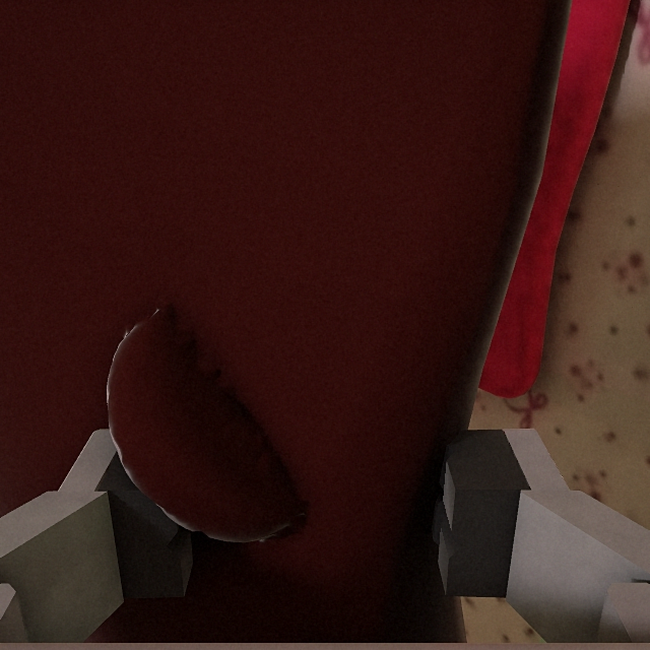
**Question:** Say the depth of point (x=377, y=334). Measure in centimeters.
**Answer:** roughly 8.3 centimeters

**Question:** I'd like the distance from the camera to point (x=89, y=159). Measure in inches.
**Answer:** roughly 3.7 inches

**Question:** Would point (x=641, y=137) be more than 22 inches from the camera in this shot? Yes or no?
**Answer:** no

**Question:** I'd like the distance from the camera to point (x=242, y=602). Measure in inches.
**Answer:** roughly 3.9 inches

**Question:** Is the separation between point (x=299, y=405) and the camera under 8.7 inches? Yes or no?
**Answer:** yes

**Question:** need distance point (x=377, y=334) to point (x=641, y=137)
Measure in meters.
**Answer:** roughly 0.187 meters

